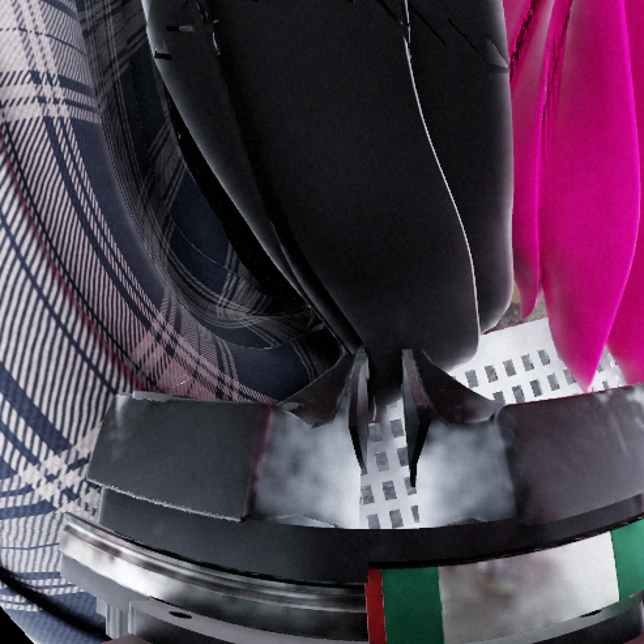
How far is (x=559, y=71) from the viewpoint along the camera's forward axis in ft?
0.226

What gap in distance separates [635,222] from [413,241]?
6.4cm

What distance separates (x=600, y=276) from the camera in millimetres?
88

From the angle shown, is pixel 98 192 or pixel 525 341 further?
pixel 525 341

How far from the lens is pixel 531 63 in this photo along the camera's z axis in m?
0.083

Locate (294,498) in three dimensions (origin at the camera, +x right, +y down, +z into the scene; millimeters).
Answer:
(-4, 22, 40)

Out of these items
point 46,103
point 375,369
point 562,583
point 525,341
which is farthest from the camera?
point 525,341

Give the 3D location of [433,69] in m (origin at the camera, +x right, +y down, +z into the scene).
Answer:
(0.022, -0.054, 0.058)

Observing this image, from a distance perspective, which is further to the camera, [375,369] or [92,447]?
[375,369]

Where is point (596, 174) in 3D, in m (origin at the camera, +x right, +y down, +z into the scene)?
(0.075, -0.040, 0.068)

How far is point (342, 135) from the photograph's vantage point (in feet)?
0.208

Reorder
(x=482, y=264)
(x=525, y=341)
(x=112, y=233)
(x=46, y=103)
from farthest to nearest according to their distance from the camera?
(x=525, y=341)
(x=482, y=264)
(x=112, y=233)
(x=46, y=103)

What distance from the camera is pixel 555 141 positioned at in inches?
3.21

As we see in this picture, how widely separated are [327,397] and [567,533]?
6.4 cm

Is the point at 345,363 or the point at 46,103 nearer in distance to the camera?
the point at 46,103

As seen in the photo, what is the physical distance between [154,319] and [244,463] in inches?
2.17

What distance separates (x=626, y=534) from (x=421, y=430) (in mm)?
56

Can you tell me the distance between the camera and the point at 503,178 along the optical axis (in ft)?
0.284

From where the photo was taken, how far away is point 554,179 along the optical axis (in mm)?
89

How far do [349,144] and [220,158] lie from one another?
1.09 inches

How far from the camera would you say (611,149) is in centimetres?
5.8

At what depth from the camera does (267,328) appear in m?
0.181

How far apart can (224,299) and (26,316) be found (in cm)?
15.7
